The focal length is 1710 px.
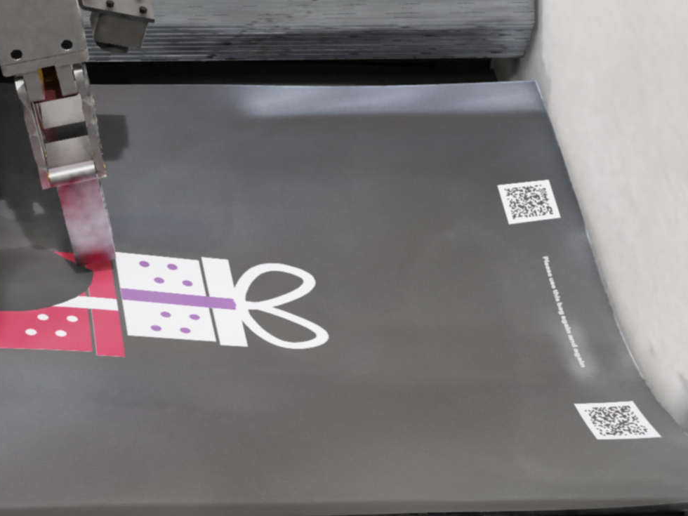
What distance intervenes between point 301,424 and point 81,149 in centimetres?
17.5

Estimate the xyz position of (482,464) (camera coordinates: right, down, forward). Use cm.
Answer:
(6.3, 9.4, 77.6)

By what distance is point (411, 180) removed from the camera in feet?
3.176

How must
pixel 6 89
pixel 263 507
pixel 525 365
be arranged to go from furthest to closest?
pixel 6 89, pixel 525 365, pixel 263 507

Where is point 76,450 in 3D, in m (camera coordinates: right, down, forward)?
(-0.115, 0.083, 0.737)

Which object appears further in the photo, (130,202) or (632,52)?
(130,202)

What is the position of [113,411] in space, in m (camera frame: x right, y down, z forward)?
(-0.103, 0.069, 0.767)

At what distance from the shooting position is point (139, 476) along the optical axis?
0.731 meters

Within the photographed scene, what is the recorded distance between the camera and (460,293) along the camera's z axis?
90.9 cm

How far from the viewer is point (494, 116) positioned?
40.02 inches

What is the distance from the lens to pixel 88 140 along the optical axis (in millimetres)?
840

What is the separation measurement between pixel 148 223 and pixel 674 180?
0.943ft

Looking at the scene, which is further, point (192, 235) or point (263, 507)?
point (192, 235)

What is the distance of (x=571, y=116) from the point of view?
987 mm

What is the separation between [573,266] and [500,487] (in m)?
0.218

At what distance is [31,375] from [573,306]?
30.3 centimetres

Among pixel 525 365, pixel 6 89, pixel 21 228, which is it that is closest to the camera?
pixel 525 365

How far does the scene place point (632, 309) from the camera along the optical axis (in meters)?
0.908

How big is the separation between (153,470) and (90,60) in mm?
347

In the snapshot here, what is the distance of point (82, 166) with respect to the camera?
2.705 ft

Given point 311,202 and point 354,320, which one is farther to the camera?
point 311,202

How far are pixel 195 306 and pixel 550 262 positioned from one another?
203mm

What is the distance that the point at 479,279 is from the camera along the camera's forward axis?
92.2 centimetres
